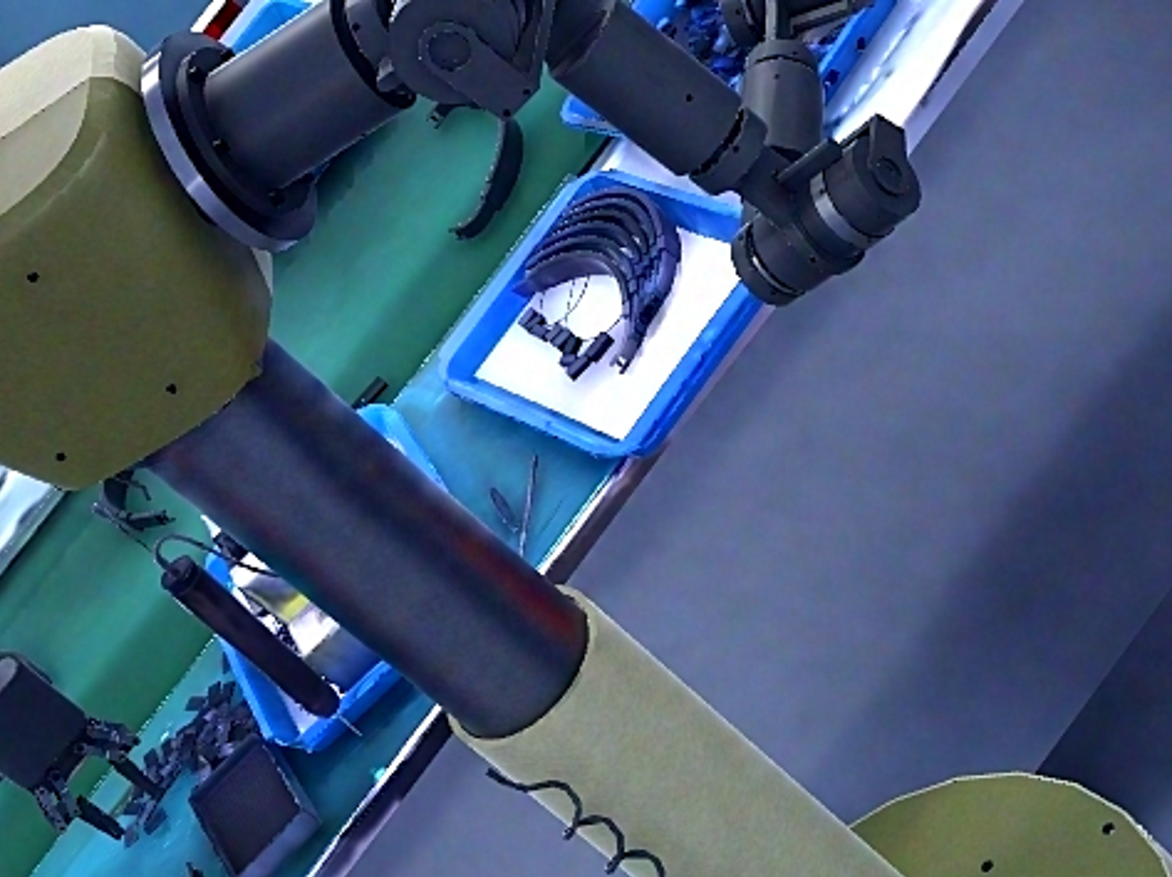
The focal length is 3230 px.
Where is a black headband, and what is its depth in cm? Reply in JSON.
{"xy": [509, 157], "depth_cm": 339.9}
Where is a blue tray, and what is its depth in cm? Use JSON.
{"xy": [501, 377], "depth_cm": 319.8}
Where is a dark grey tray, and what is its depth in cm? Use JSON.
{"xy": [271, 801], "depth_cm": 304.3}
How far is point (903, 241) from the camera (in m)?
4.251
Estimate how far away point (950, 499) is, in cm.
391.7
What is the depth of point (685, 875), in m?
2.754
